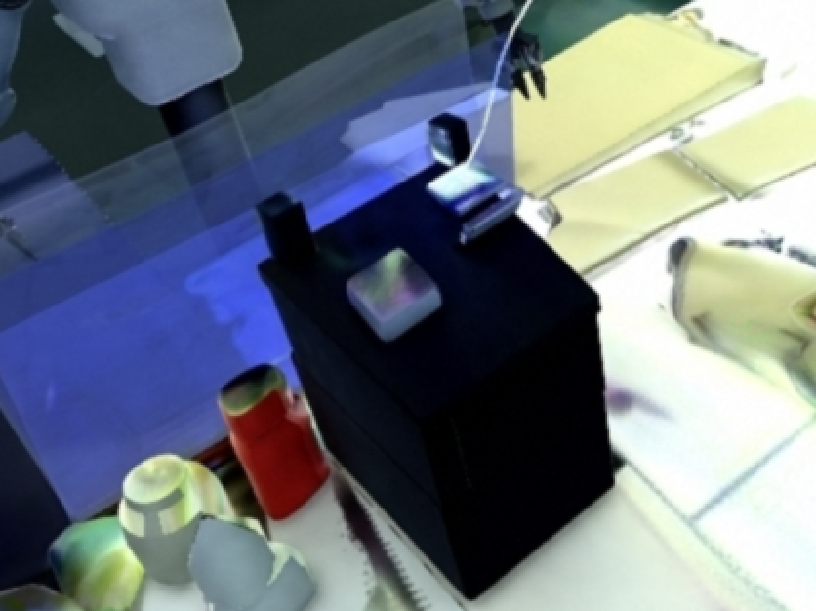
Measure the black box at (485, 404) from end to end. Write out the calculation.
True size ~ 48.5 cm
Edges: (349, 212), (569, 522)
Size in pixels = sqrt((569 - 349)**2 + (522 - 212)**2) = 380 px
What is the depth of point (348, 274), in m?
1.253
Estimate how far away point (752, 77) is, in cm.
213.0
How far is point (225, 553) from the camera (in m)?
1.198
